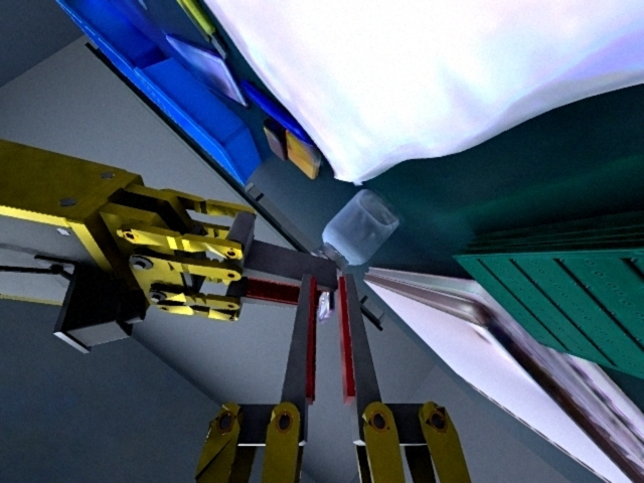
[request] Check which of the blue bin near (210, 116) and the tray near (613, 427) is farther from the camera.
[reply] Looks like the blue bin.
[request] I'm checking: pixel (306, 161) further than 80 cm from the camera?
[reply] No
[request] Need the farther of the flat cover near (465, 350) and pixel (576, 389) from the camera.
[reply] The farther one is the flat cover near (465, 350).
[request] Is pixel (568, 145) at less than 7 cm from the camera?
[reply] No
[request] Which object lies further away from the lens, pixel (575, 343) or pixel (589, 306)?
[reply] It would be pixel (575, 343).
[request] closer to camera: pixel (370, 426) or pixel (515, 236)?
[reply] Pixel (370, 426) is the nearer one.
